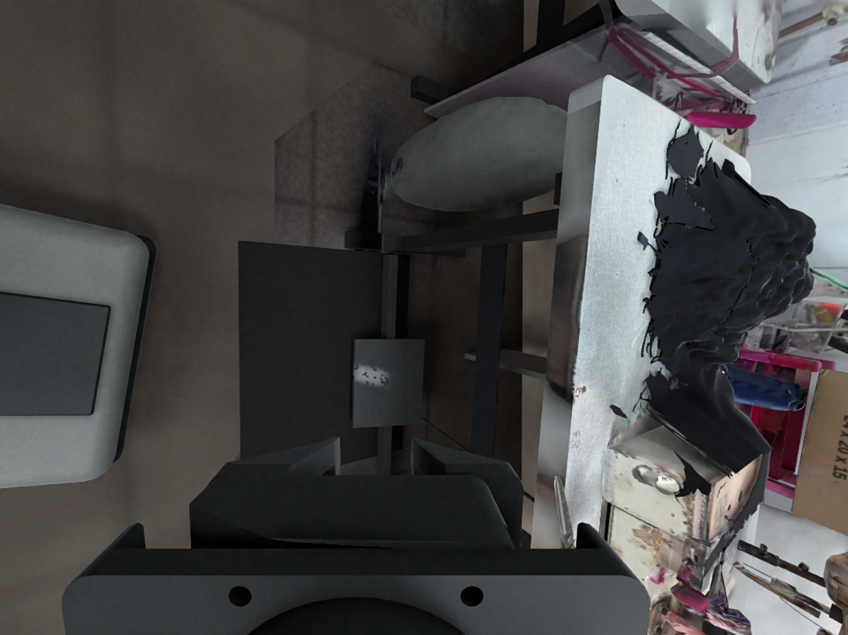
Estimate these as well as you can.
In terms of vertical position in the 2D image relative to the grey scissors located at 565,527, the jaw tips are further up.
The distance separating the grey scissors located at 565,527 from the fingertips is 38.8cm.
